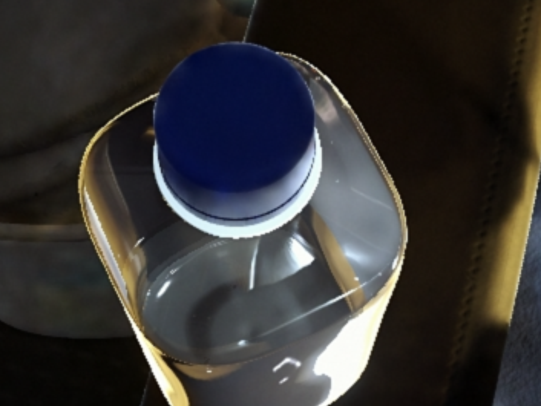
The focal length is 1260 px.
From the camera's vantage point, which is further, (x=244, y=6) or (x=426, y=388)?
(x=244, y=6)

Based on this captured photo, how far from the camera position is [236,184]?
219mm

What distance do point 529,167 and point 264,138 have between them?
21.6cm

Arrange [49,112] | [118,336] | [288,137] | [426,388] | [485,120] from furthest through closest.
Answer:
[118,336], [49,112], [485,120], [426,388], [288,137]

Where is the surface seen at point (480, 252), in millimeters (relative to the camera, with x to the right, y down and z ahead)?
(67, 16, 406)

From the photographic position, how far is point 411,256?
404 millimetres

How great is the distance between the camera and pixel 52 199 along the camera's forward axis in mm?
822

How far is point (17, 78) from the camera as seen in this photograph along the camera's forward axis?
2.714ft

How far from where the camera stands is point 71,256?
2.780 ft

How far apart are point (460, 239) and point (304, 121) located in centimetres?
19.4

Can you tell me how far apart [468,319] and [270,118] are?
19.3 cm

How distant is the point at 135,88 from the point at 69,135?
0.054m

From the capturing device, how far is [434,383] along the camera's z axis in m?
0.391

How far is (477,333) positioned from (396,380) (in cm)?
3.0

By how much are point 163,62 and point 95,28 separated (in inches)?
2.00

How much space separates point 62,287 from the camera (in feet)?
3.025

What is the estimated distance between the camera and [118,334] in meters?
1.093

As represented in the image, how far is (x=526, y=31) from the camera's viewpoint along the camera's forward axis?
434 millimetres

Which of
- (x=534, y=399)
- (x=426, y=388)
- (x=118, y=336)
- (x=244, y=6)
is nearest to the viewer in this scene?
(x=426, y=388)

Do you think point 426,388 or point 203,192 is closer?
point 203,192

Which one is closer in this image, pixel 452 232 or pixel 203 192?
pixel 203 192

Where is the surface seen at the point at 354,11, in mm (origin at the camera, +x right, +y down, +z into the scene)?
(29, -65, 435)

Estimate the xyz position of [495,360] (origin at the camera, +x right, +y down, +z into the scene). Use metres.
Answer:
(0.070, 0.049, 0.398)
